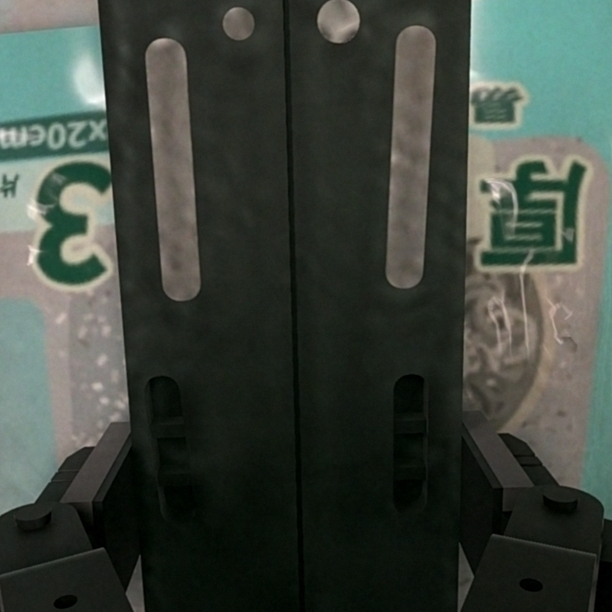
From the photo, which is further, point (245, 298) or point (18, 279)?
point (18, 279)

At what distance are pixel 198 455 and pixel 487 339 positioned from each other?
2.53 inches

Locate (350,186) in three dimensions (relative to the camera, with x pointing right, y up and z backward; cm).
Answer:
(0.8, 2.1, -12.5)

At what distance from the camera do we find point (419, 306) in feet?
0.427

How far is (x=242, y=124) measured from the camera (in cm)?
12.3

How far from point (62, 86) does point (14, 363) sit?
60 millimetres

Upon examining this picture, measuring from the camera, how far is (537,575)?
81 mm

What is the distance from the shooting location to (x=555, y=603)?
0.250 feet

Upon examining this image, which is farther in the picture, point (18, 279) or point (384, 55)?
point (18, 279)

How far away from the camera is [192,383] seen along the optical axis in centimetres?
13.2

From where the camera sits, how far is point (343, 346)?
0.432 feet

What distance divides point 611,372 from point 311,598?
0.275 ft

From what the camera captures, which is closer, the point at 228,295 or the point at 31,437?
the point at 228,295

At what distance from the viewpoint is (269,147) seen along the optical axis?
12.4 cm

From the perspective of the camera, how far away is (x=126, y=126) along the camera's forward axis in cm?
12.3

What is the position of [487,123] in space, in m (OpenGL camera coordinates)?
(0.039, 0.039, -0.157)

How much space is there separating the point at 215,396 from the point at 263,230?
31 mm

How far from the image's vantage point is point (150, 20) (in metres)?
0.119

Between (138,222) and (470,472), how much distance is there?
0.238 ft

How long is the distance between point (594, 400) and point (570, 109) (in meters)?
0.065

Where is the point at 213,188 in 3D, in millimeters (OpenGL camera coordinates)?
(-16, 20, -125)
